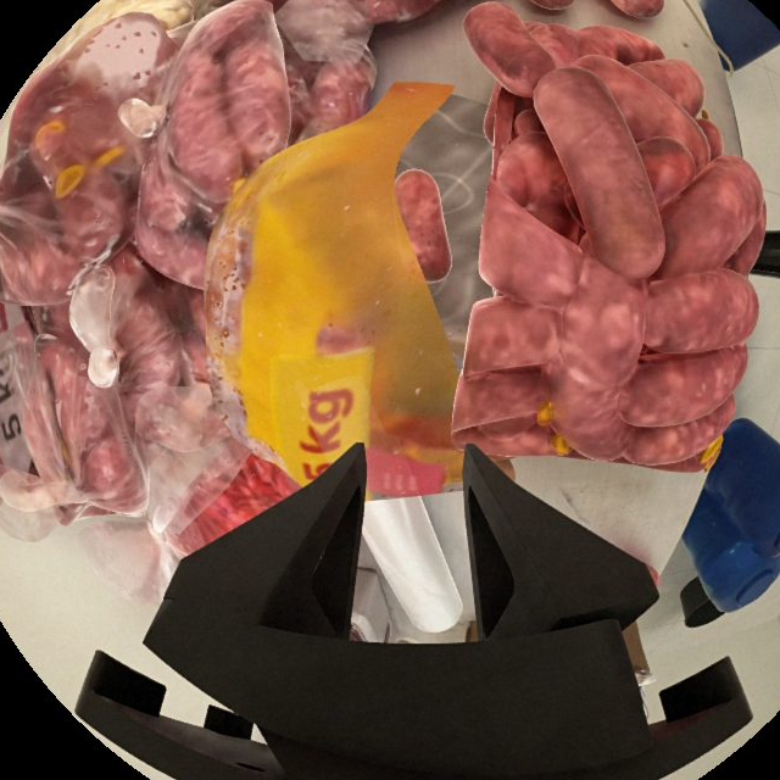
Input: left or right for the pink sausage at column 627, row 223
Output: right
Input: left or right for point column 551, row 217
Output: right
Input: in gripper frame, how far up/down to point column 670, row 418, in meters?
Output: 0.012 down
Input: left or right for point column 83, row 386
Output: left
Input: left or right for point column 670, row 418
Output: right
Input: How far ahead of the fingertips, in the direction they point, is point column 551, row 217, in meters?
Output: 0.086
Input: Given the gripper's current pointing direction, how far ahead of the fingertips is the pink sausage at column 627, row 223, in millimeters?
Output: 43
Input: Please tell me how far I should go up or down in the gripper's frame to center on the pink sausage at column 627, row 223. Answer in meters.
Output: 0.081 up
